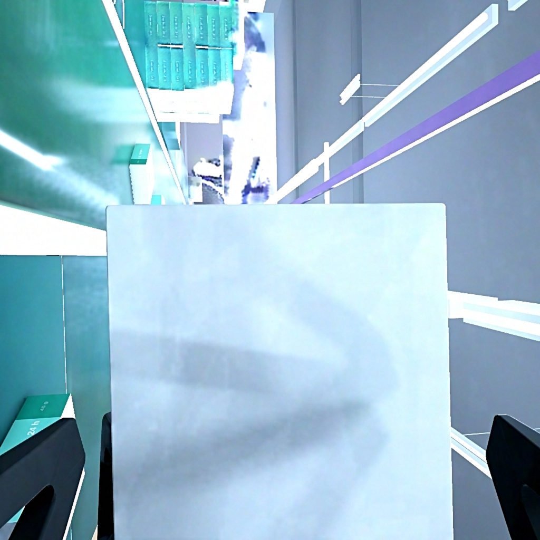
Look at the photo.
- How far is the spot at pixel 82,170 from where the picture was taken?
a: 0.600 m
b: 0.423 m
- a
- how far past the spot at pixel 98,533 is the spot at pixel 129,35, depth-wise
a: 0.832 m
b: 0.430 m
- a
- Which is nearer to the camera, would you say: the spot at pixel 233,244 or the spot at pixel 91,420?
a: the spot at pixel 91,420
b: the spot at pixel 233,244
- b
- Estimate how far from the lens the spot at pixel 87,328 is.
a: 1.211 m
b: 0.149 m
c: 0.602 m
d: 0.299 m
- c
- Does the spot at pixel 103,379 fall at a range of less than 1 m from the camera?
a: No
b: Yes
- b
- Find the real distance, not the image one, between the spot at pixel 91,420 and the spot at pixel 129,35.
a: 1.831 m
b: 0.848 m
c: 0.393 m
- b
